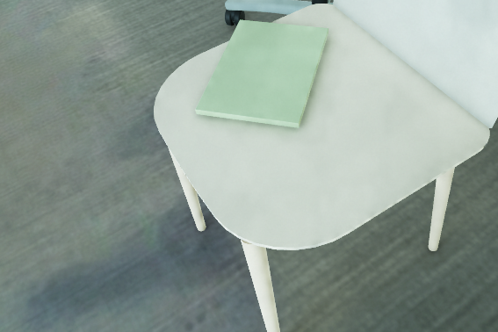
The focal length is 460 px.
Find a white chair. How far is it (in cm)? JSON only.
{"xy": [423, 83], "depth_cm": 76.0}
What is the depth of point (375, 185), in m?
0.646
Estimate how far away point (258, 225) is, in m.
0.620
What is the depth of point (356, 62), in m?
0.799
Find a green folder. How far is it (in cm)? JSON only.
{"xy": [279, 78], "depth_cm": 76.6}
